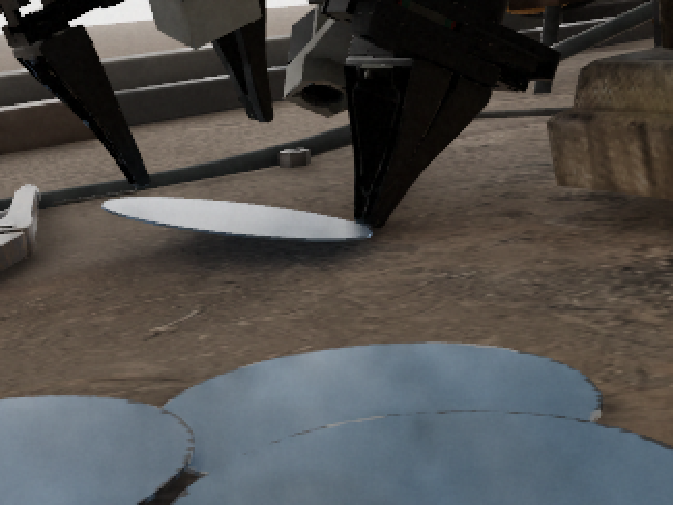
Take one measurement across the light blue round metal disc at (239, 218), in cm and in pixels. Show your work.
True size ≈ 11.5 cm
Endpoints: (101, 205), (370, 232)
Size in the image = √((370 − 101)² + (232 − 205)²) = 270 px
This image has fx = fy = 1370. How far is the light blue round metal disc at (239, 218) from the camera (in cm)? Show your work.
Depth = focal length × true size ÷ size in the image = 1370 × 11.5 ÷ 270 = 58.4 cm
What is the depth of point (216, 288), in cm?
52.7
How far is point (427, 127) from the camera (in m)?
0.592
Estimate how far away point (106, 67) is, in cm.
121.9
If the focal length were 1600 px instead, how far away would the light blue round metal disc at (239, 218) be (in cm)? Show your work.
Depth = focal length × true size ÷ size in the image = 1600 × 11.5 ÷ 270 = 68.1 cm
